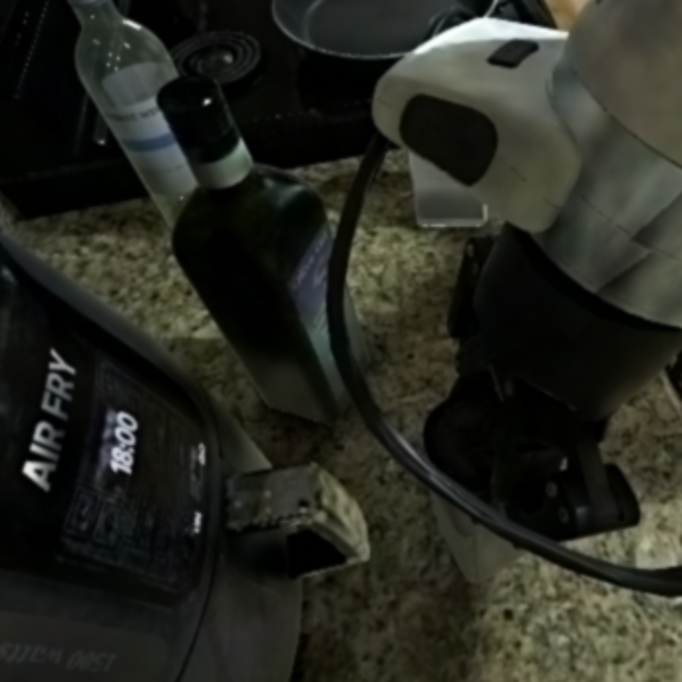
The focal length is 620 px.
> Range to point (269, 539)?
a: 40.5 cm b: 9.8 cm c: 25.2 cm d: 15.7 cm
a: 40.5 cm
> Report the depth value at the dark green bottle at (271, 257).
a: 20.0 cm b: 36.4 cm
b: 36.4 cm
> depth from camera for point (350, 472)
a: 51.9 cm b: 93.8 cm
a: 51.9 cm
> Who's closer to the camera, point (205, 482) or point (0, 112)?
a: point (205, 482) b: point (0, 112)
a: point (205, 482)
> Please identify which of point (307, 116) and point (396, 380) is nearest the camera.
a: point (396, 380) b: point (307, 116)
a: point (396, 380)
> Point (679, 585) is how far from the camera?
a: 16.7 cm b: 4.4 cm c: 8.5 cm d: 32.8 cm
a: 16.7 cm
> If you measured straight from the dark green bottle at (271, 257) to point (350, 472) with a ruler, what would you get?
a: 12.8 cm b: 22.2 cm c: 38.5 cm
b: 22.2 cm
